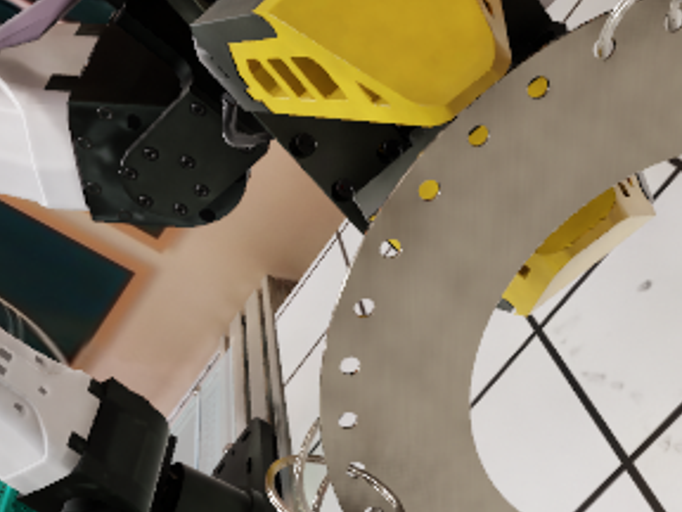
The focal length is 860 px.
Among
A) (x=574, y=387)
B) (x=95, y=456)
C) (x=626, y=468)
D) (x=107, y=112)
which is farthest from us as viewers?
(x=95, y=456)

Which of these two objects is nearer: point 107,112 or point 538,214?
point 538,214

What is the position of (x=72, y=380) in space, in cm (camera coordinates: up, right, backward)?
(-7.2, -15.6, -48.8)

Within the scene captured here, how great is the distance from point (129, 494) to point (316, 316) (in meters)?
0.242

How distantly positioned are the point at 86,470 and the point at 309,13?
15.18 inches

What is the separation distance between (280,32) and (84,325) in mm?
747

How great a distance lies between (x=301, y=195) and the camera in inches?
31.93

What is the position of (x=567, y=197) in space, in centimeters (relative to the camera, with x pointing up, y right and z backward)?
(1.0, 3.7, -14.5)

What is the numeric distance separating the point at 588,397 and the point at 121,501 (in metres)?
0.262

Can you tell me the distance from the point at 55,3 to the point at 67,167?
70 mm

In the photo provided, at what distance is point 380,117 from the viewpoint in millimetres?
145

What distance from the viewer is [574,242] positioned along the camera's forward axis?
5.78 inches

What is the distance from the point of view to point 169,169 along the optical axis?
304 mm

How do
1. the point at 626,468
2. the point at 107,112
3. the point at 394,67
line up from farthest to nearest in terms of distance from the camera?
the point at 626,468, the point at 107,112, the point at 394,67

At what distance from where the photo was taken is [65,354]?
85.4 cm

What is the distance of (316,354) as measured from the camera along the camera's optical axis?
648 millimetres

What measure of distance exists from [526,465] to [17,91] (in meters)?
0.266

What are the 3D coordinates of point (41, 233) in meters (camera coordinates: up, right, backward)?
(0.021, -0.284, -0.793)

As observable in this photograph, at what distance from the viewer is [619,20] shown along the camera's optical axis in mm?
130

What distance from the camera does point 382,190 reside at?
0.206 m

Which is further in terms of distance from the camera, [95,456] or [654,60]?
[95,456]

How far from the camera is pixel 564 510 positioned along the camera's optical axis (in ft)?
1.185
